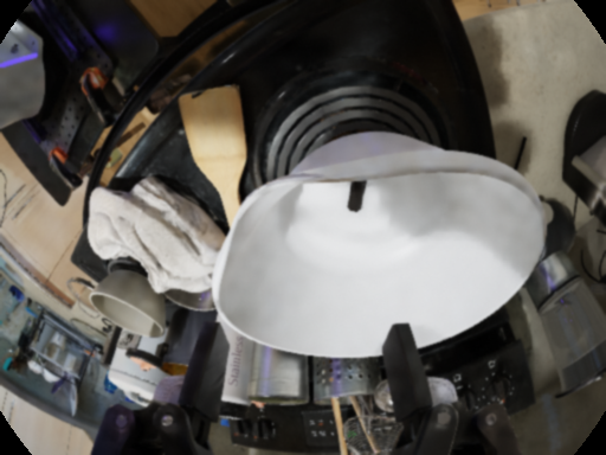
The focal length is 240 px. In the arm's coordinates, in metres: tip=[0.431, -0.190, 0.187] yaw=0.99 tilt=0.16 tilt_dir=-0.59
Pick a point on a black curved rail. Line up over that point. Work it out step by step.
Black curved rail: pixel (173, 62)
Where the gripper would land: (304, 162)
Gap right in the image ≈ -0.150 m
Gap up in the image ≈ 0.100 m
Image right, in the arm's axes = (cos(yaw), sin(yaw)) = (cos(0.99), sin(0.99)) = (0.549, 0.836)
Image up, in the arm's axes = (-sin(yaw), cos(yaw)) = (-0.836, 0.549)
Move = gap right × image right + gap up × image up = -0.150 × (0.549, 0.836) + 0.100 × (-0.836, 0.549) = (-0.166, -0.070) m
Target = tip + move = (0.431, -0.190) + (-0.166, -0.070) = (0.265, -0.260) m
Distance to move = √((-0.166)² + (-0.070)²) = 0.180 m
Lined up to begin with (within 0.02 m)? 0.180 ≥ 0.02, so no
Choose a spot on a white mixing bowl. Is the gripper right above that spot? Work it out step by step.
White mixing bowl: pixel (354, 276)
Where the gripper would land: (304, 162)
Gap right in the image ≈ 0.069 m
Gap up in the image ≈ -0.167 m
Image right, in the arm's axes = (cos(yaw), sin(yaw)) = (cos(0.99), sin(0.99)) = (0.549, 0.836)
Image up, in the arm's axes = (-sin(yaw), cos(yaw)) = (-0.836, 0.549)
Move = gap right × image right + gap up × image up = 0.069 × (0.549, 0.836) + (-0.167) × (-0.836, 0.549) = (0.177, -0.034) m
Target = tip + move = (0.431, -0.190) + (0.177, -0.034) = (0.608, -0.224) m
Distance to move = √(0.177² + (-0.034)²) = 0.180 m
Lined up (within 0.02 m)? 0.180 ≥ 0.02, so no
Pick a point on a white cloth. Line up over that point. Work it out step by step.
White cloth: pixel (175, 244)
Where the gripper would land: (304, 162)
Gap right in the image ≈ -0.142 m
Gap up in the image ≈ -0.080 m
Image right, in the arm's axes = (cos(yaw), sin(yaw)) = (cos(0.99), sin(0.99)) = (0.549, 0.836)
Image up, in the arm's axes = (-sin(yaw), cos(yaw)) = (-0.836, 0.549)
Move = gap right × image right + gap up × image up = -0.142 × (0.549, 0.836) + (-0.080) × (-0.836, 0.549) = (-0.011, -0.163) m
Target = tip + move = (0.431, -0.190) + (-0.011, -0.163) = (0.420, -0.353) m
Distance to move = √((-0.011)² + (-0.163)²) = 0.163 m
Lined up to begin with (within 0.02 m)? 0.163 ≥ 0.02, so no
